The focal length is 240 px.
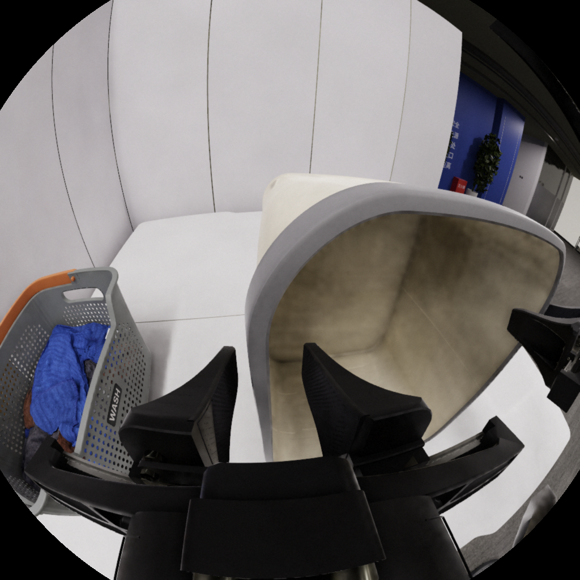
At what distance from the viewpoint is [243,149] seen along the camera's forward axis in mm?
801

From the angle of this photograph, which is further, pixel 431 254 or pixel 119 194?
pixel 119 194

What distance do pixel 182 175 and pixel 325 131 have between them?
0.609 metres

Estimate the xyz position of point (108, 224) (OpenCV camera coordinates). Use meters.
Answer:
(-0.664, -0.239, 0.658)

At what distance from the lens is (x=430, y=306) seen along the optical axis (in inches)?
11.19

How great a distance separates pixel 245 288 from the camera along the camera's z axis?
56.6cm

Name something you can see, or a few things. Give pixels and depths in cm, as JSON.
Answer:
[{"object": "grey perforated basket", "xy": [49, 308], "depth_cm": 29.2}]

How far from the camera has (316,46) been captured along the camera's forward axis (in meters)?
0.538

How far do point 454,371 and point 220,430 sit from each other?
0.293m

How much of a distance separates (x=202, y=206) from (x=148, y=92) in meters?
0.560

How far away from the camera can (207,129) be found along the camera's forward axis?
0.716 m

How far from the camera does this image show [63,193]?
0.375 meters

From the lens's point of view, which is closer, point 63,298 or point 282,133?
point 63,298

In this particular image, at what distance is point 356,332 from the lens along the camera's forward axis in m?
0.400

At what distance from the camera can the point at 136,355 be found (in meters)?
0.318

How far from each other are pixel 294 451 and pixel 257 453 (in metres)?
0.055

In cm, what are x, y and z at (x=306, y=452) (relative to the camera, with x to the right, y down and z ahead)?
(2.5, 24.0, 28.8)

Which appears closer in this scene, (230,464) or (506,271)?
(230,464)
